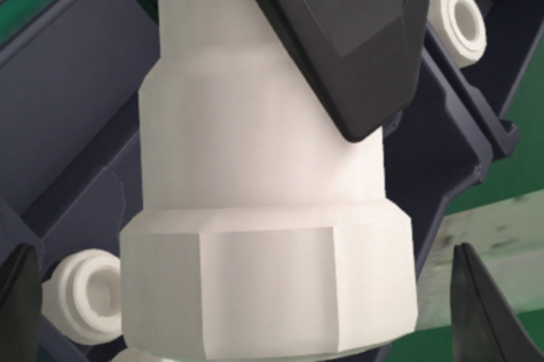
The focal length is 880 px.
Is the gripper going to be short of point x=101, y=304 even after moving 200 mm in the direction it points? (Y/N)
Answer: N.
On which side, left or right, of the fingers is point x=411, y=203?
Answer: right
How long is a straight line from the fingertips to point x=104, y=316 in mm?
Answer: 149
